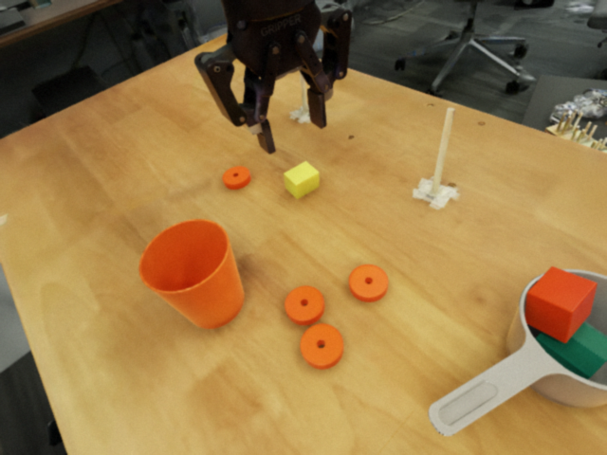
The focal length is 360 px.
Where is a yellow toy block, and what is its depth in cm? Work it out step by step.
Position in the image: (302, 184)
Edge pixels: (295, 167), (309, 192)
Size in pixels = √((309 - 295)² + (192 - 167)²) = 29 px
Actual size ≈ 3.4 cm
Distance = focal length · actual size / size in pixels = 360 · 3.4 / 29 = 42.2 cm
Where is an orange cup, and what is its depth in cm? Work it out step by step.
Position in the image: (177, 263)
Edge pixels: (157, 235), (243, 303)
Size in pixels = √((243 - 157)² + (303 - 235)²) = 110 px
Actual size ≈ 10.2 cm
Distance = focal length · actual size / size in pixels = 360 · 10.2 / 110 = 33.4 cm
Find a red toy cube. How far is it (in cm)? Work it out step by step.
Position in the image: (562, 303)
Edge pixels: (544, 332), (573, 274)
Size in pixels = √((573 - 544)² + (332 - 274)²) = 65 px
Actual size ≈ 4.5 cm
Distance = focal length · actual size / size in pixels = 360 · 4.5 / 65 = 24.9 cm
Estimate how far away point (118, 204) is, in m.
0.49
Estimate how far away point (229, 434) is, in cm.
27.8
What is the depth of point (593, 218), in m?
0.36
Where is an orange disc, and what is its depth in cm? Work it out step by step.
Position in the image: (325, 361)
Edge pixels: (315, 325), (329, 367)
Size in pixels = √((329 - 315)² + (367 - 325)²) = 44 px
Actual size ≈ 3.7 cm
Distance = focal length · actual size / size in pixels = 360 · 3.7 / 44 = 30.3 cm
